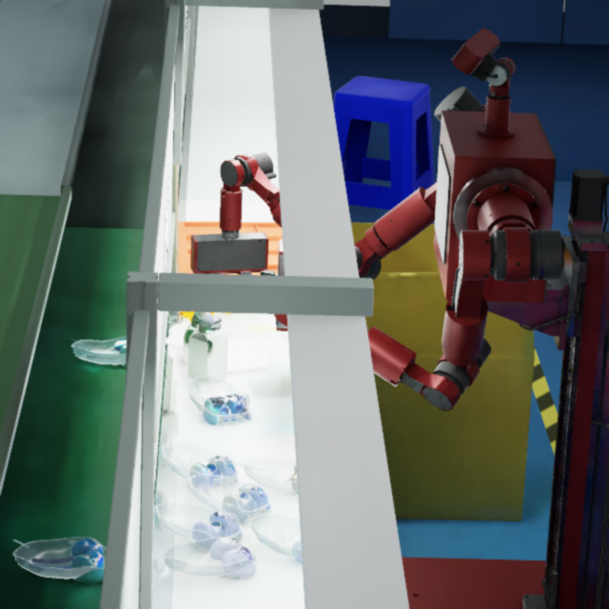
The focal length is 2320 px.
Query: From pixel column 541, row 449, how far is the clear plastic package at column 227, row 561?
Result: Around 254 cm.
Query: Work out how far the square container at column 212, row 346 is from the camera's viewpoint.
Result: It's about 457 cm away.
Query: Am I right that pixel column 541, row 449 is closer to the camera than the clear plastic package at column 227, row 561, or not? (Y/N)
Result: N
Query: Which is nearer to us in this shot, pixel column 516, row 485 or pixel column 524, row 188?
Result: Pixel column 524, row 188 is in front.
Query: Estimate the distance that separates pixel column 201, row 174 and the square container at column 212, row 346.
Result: Approximately 142 cm.
